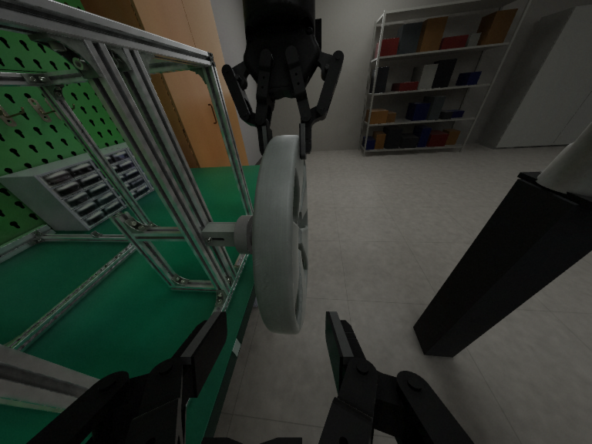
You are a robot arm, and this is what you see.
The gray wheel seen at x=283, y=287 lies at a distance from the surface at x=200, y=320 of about 32.3cm.
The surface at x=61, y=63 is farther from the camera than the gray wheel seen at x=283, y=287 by 56.3cm.
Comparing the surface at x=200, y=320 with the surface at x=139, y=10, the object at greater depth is the surface at x=139, y=10.
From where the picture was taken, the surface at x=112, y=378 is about 7.1cm away.
